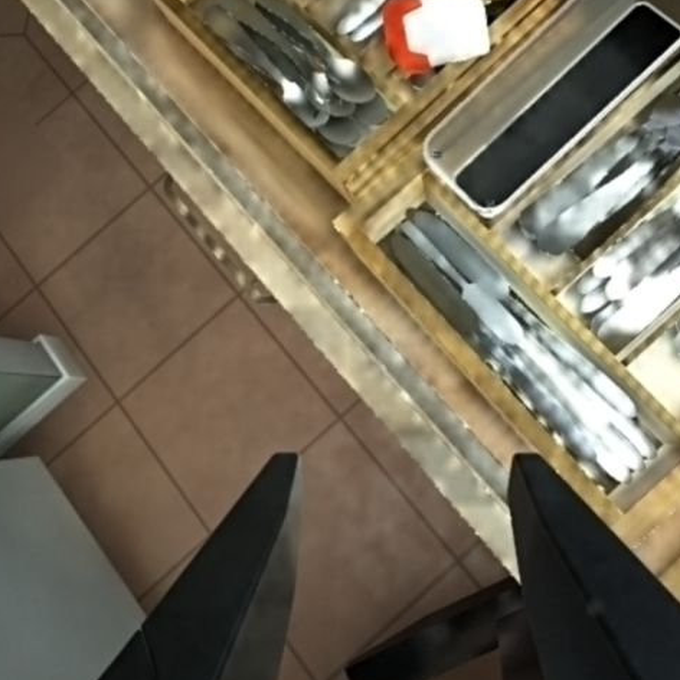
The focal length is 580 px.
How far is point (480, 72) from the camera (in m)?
0.44
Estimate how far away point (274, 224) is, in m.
0.39
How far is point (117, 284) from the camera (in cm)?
130.3
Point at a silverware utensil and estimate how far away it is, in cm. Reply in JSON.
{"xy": [568, 234], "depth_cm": 44.1}
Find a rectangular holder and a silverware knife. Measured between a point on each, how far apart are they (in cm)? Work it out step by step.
Rectangular holder: pixel (578, 54), depth: about 44.8 cm
Silverware knife: pixel (447, 298), depth: about 44.0 cm
Gap across the image: about 21.6 cm
Depth gap = 44.8 - 44.0 = 0.8 cm
Distance = sqrt(gap across the image^2 + depth gap^2) = sqrt(21.6^2 + 0.8^2) = 21.6 cm
